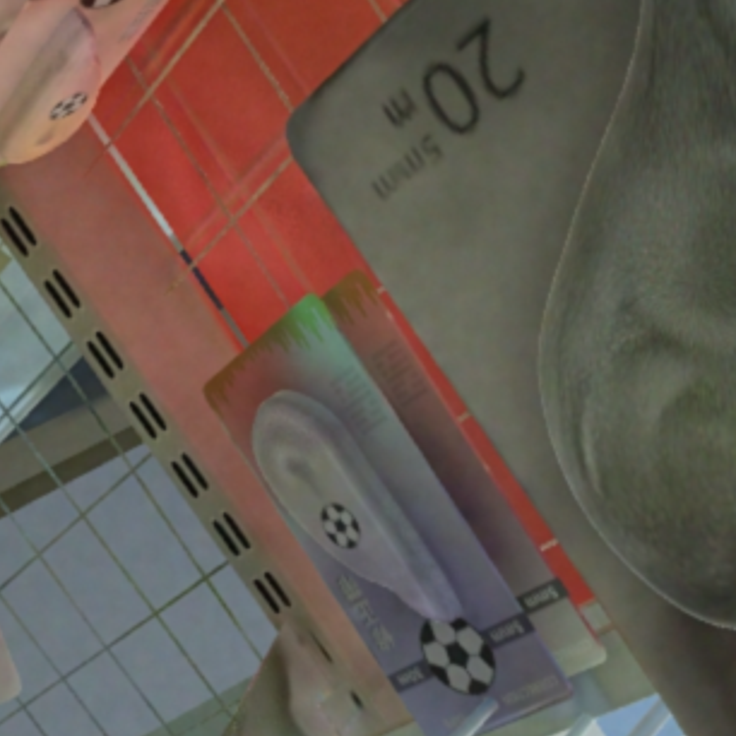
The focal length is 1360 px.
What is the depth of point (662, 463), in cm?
18.8
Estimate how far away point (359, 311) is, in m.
0.473
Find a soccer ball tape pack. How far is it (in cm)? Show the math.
Position in the image: (321, 436)
Opposite edges: (256, 339), (507, 723)
Apparent size = √((507 - 256)² + (723 - 339)²) = 459 px
Physical size ≈ 16.1 cm
Distance from the camera = focal length · physical size / apparent size = 1360 · 16.1 / 459 = 47.7 cm
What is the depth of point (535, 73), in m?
0.187
